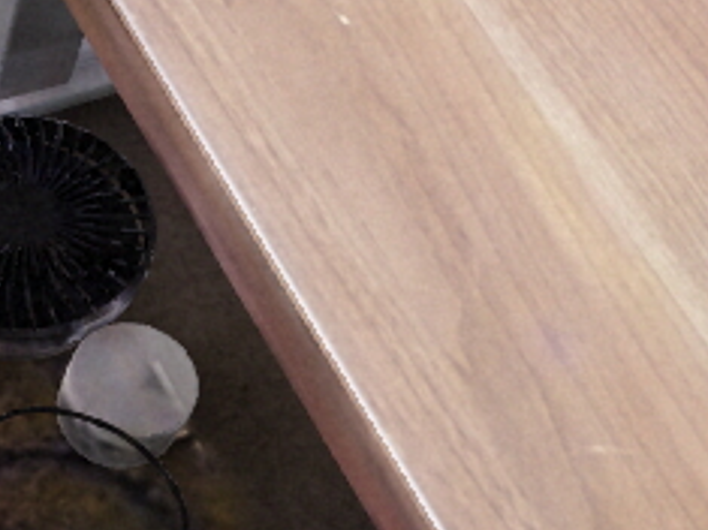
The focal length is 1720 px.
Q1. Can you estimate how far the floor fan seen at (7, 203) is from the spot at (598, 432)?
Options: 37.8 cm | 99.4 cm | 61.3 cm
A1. 99.4 cm

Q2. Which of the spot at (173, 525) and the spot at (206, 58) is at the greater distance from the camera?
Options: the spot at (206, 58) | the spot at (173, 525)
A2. the spot at (173, 525)

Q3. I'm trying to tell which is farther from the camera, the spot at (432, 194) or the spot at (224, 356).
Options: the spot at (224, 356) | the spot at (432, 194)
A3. the spot at (224, 356)

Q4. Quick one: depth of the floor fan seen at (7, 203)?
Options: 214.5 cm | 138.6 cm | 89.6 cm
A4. 138.6 cm

